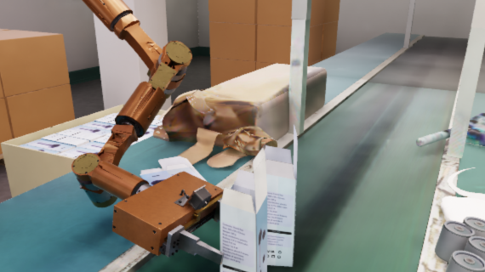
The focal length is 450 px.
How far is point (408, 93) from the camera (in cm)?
195.2
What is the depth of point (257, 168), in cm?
55.0
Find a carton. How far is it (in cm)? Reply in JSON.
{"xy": [245, 195], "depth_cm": 55.5}
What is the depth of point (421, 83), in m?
2.170
